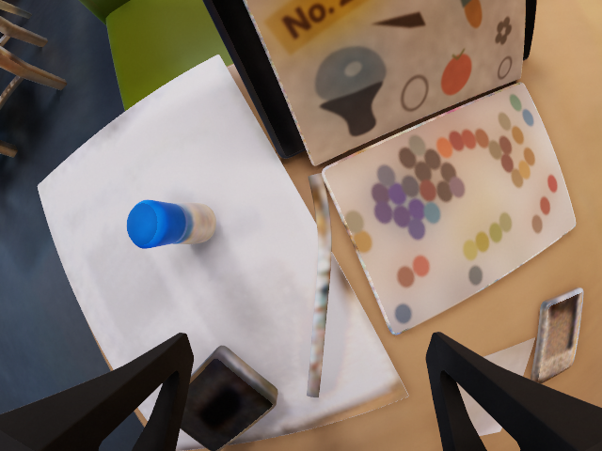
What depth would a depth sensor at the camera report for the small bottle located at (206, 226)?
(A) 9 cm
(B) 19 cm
B

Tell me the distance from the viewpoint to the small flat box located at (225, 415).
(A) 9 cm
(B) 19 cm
B

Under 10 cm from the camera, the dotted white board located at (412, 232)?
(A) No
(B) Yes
A

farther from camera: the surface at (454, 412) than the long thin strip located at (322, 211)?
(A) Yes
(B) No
B

